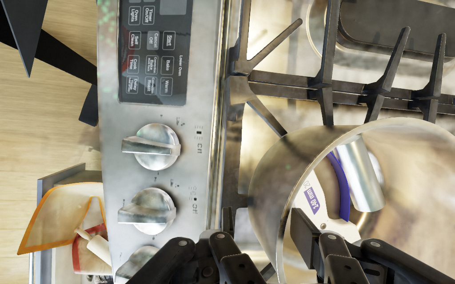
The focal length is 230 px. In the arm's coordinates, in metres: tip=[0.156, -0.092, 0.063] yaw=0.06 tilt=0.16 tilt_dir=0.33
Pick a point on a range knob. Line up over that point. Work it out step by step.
Range knob: pixel (161, 153)
Where the gripper would land: (235, 186)
Offset right in the image ≈ -0.076 m
Offset up in the image ≈ 0.038 m
Image right, in the arm's axes = (cos(yaw), sin(yaw)) = (cos(0.06), sin(0.06)) = (0.998, 0.060)
Image up, in the arm's axes = (-sin(yaw), cos(yaw)) = (-0.060, 0.998)
Move = offset right × image right + offset up × image up = -0.076 × (0.998, 0.060) + 0.038 × (-0.060, 0.998) = (-0.078, 0.033) m
Target = tip + move = (0.156, -0.092) + (-0.078, 0.033) = (0.078, -0.059) m
Length of the move = √((-0.078)² + 0.033²) = 0.085 m
Lined up to begin with (within 0.02 m)? 0.085 ≥ 0.02, so no
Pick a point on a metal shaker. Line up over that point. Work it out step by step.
Metal shaker: pixel (363, 186)
Where the gripper would land: (235, 186)
Offset right in the image ≈ 0.128 m
Offset up in the image ≈ 0.006 m
Image right, in the arm's axes = (cos(yaw), sin(yaw)) = (cos(0.06), sin(0.06)) = (0.998, 0.060)
Image up, in the arm's axes = (-sin(yaw), cos(yaw)) = (-0.060, 0.998)
Move = offset right × image right + offset up × image up = 0.128 × (0.998, 0.060) + 0.006 × (-0.060, 0.998) = (0.127, 0.014) m
Target = tip + move = (0.156, -0.092) + (0.127, 0.014) = (0.283, -0.078) m
Length of the move = √(0.127² + 0.014²) = 0.128 m
Lined up to begin with (within 0.02 m)? 0.128 ≥ 0.02, so no
